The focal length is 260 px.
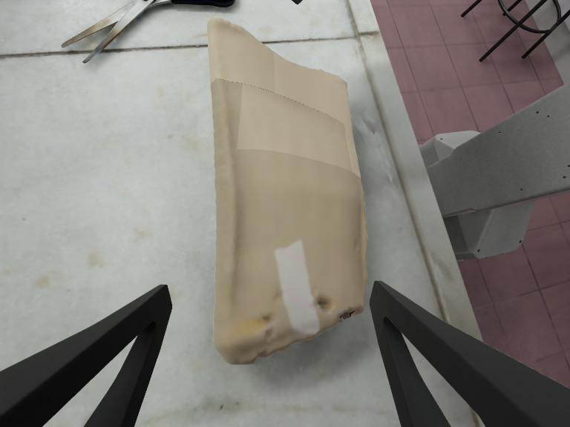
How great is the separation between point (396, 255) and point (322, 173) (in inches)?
5.26

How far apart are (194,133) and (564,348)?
1931 mm

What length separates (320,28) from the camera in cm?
29.8

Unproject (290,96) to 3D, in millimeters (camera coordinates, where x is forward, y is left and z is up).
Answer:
(183, -4, 84)

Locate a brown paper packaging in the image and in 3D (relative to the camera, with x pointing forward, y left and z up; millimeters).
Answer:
(322,278), at (166, -24, -42)

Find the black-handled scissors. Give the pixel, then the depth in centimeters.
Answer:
(126, 11), 25.6 centimeters

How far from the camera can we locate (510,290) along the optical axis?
128.0 cm

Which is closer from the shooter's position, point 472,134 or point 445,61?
point 472,134

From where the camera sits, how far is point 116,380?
8.8 centimetres

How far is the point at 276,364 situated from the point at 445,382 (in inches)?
6.19

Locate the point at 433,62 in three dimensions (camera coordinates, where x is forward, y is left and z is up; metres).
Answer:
(1.527, -0.887, 0.904)

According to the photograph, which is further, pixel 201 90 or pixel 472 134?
pixel 472 134

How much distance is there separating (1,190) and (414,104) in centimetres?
167.3

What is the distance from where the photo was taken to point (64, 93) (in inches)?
9.25

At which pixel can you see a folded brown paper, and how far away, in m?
(248, 67), 0.172 m

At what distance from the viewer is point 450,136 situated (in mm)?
973

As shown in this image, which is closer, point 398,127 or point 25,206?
point 25,206

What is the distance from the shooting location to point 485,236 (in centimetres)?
86.1

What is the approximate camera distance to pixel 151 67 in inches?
10.00

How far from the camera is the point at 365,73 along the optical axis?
29.4 cm
